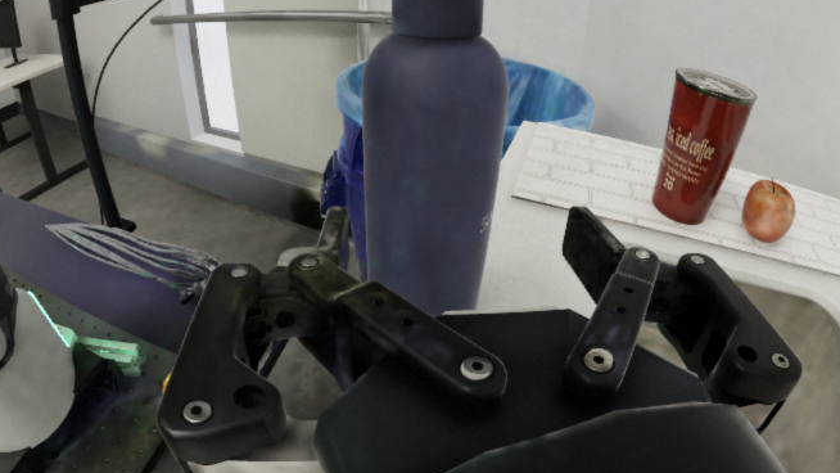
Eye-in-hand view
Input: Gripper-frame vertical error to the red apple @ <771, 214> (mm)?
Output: It's 66mm down in the gripper's frame.
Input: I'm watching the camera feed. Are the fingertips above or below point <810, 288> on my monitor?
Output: The fingertips appear above point <810, 288> in the camera image.
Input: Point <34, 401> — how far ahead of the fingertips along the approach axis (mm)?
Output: 7mm along the approach axis.
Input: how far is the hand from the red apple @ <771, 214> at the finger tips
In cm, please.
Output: Something like 38.4cm.
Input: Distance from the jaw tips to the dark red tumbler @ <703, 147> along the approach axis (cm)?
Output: 15.7cm ahead.
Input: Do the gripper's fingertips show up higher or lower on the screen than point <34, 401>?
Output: The gripper's fingertips are higher in the image.
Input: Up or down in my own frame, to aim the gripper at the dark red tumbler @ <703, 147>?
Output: Move the gripper down.
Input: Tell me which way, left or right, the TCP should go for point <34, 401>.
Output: Left, as far as I can tell.
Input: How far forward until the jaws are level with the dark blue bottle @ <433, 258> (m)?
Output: Estimated 0.031m.
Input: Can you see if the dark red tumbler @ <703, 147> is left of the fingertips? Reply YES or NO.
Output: NO
